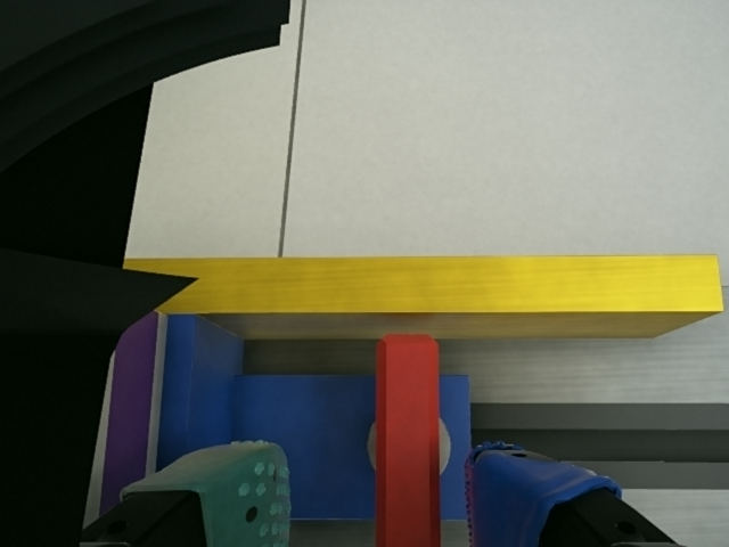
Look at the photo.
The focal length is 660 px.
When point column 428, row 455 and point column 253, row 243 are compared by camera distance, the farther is point column 253, row 243.
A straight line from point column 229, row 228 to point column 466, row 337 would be 11.4 cm long.
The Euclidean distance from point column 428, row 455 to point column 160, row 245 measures 16.0 cm.
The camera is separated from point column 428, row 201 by 24.5 cm.
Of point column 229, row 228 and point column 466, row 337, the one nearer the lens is point column 466, row 337.
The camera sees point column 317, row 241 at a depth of 24.5 cm.
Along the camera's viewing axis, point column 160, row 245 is 24.9 cm out.
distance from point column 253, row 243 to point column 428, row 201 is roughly 6.7 cm
